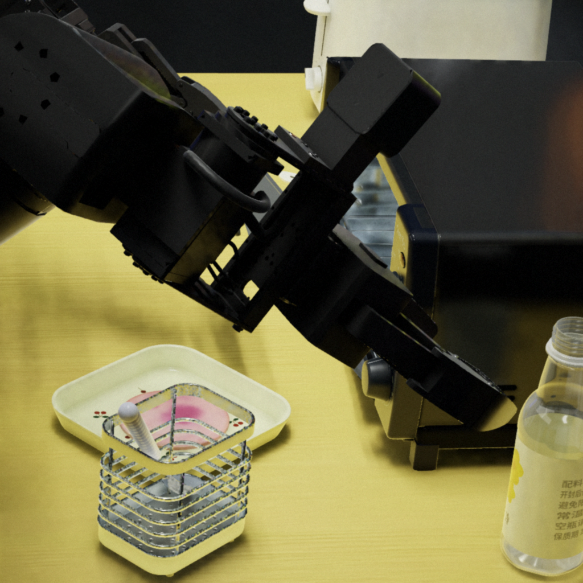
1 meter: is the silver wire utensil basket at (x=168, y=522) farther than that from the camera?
Yes
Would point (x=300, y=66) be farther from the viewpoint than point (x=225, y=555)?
Yes
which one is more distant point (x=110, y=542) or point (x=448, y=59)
Point (x=448, y=59)
